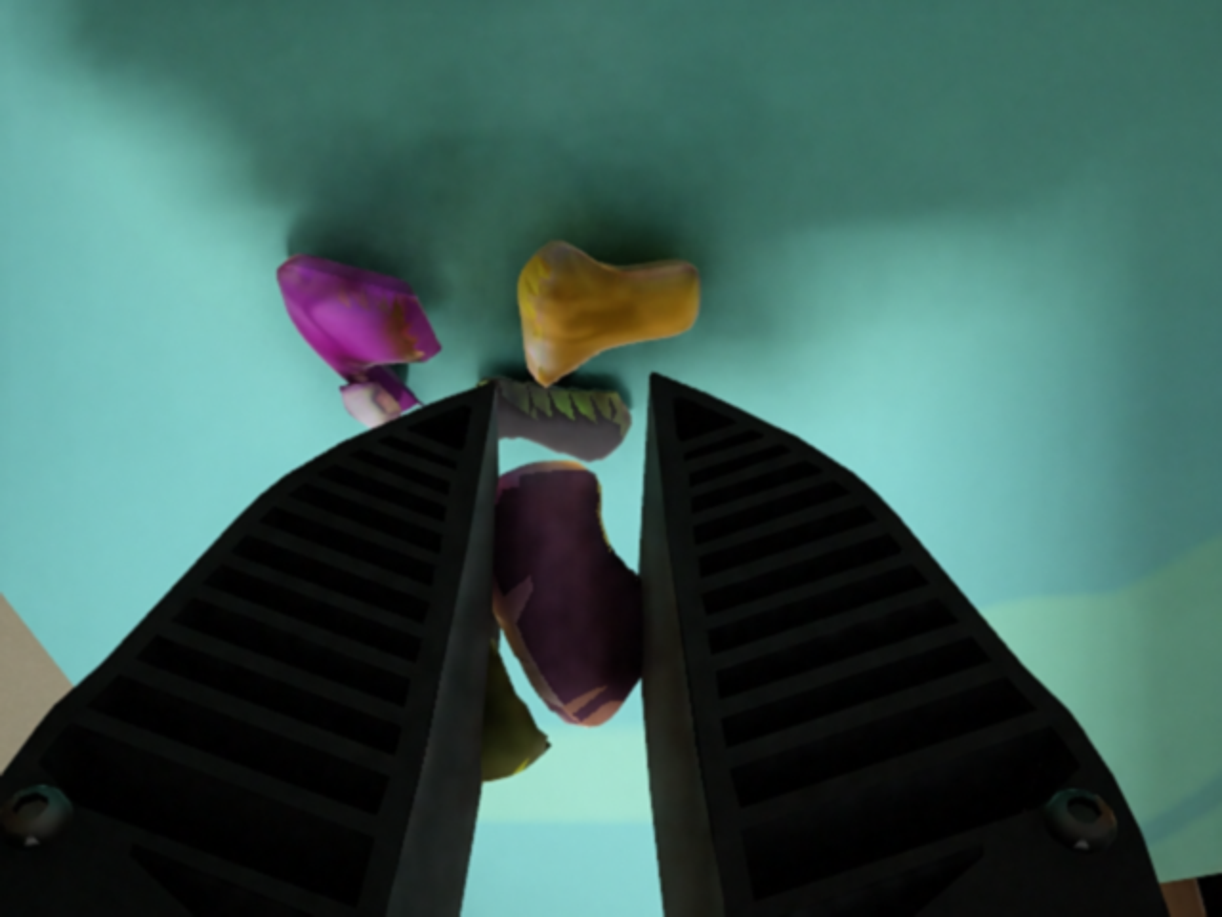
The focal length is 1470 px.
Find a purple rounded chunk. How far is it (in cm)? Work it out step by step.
Pixel: (560, 554)
Edges: (568, 460), (568, 724)
Size in the image = 724 - 460 = 264 px
Real size ≈ 2.1 cm
Distance from the camera = focal length * real size / size in the image = 1470 * 2.1 / 264 = 11.7 cm
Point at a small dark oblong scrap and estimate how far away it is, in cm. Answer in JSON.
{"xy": [585, 436], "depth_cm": 17.0}
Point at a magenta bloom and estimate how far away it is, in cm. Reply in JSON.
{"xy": [354, 341], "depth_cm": 15.6}
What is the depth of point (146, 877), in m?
0.077
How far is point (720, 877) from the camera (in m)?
0.077
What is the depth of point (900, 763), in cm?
8.3
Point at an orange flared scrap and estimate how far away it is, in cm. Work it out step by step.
Pixel: (562, 339)
Edges: (521, 325), (684, 259)
Size in the image = sqrt((684 - 521)^2 + (325 - 259)^2) = 176 px
Real size ≈ 1.9 cm
Distance from the camera = focal length * real size / size in the image = 1470 * 1.9 / 176 = 15.9 cm
